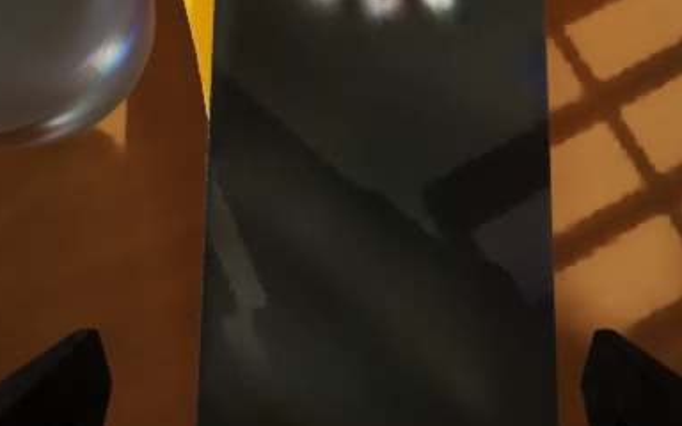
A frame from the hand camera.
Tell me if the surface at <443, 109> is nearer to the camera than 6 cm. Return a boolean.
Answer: False
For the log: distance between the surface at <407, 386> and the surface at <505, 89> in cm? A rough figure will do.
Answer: 6 cm
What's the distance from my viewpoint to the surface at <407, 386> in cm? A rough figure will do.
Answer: 13 cm
